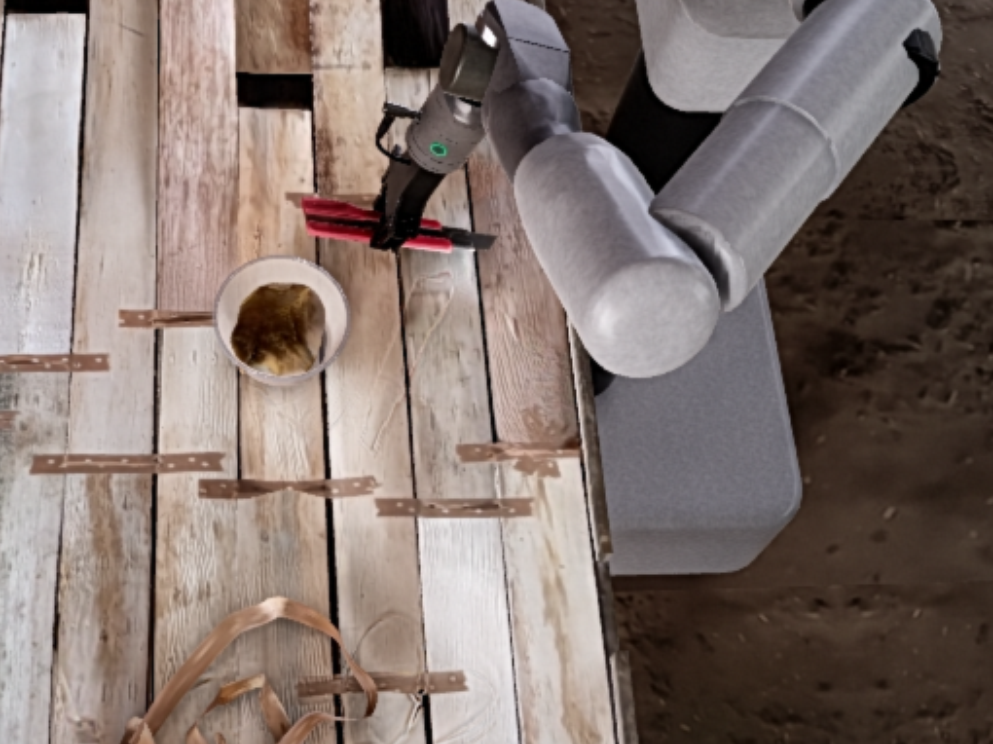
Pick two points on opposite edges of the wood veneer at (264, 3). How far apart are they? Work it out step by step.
Real size ≈ 7.7 cm
Edges: (233, 5), (309, 2)
Apparent size = √((309 - 233)² + (5 - 2)²) = 76 px
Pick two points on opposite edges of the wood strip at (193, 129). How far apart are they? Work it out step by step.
Real size ≈ 7.6 cm
Edges: (158, 129), (237, 129)
Apparent size = 237 - 158 = 79 px
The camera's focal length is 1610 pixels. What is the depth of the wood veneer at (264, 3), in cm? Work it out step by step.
Distance from the camera = focal length · real size / apparent size = 1610 · 7.7 / 76 = 163.1 cm
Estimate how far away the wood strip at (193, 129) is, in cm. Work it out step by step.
Distance from the camera = focal length · real size / apparent size = 1610 · 7.6 / 79 = 154.9 cm
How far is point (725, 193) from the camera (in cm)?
99.3
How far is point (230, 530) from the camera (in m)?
1.369
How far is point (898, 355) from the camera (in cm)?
248.5
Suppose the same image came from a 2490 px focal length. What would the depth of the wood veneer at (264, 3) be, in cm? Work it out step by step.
Distance from the camera = focal length · real size / apparent size = 2490 · 7.7 / 76 = 252.3 cm
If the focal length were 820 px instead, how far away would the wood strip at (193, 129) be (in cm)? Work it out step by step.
Distance from the camera = focal length · real size / apparent size = 820 · 7.6 / 79 = 78.9 cm
